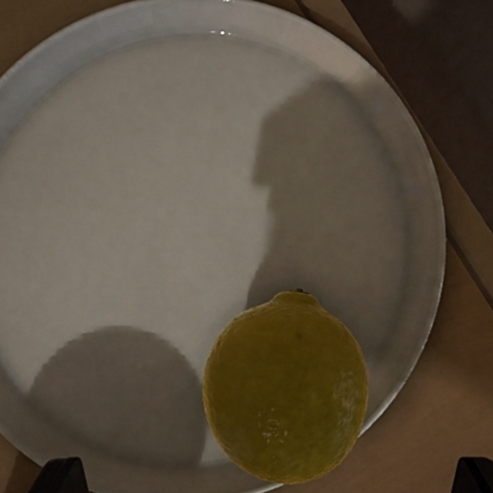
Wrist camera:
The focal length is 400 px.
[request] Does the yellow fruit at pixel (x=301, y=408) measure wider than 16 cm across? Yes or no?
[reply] No
